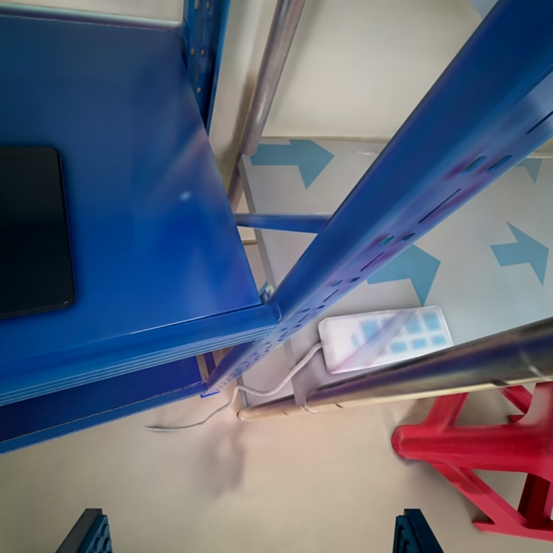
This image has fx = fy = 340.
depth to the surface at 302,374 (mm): 501
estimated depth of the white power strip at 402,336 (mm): 542
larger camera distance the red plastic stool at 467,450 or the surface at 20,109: red plastic stool at 467,450
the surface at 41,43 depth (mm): 357
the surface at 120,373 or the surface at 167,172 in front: surface at 120,373
